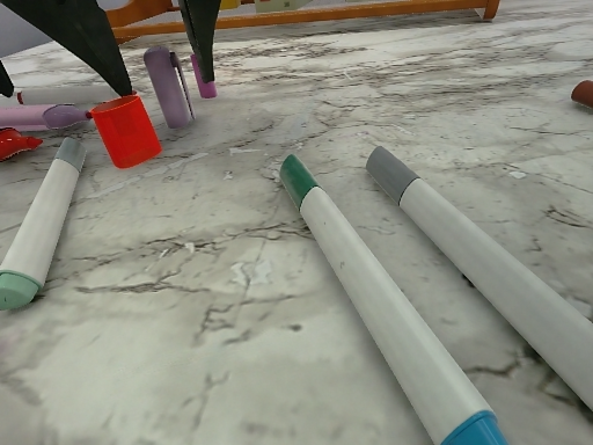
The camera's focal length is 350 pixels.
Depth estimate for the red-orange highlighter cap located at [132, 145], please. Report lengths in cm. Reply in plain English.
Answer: The depth is 18.4 cm.
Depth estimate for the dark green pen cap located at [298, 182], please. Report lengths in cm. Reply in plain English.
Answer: The depth is 13.8 cm.
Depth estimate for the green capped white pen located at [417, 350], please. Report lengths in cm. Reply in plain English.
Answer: The depth is 7.6 cm.
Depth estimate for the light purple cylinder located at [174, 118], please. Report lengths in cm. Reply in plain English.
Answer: The depth is 22.1 cm.
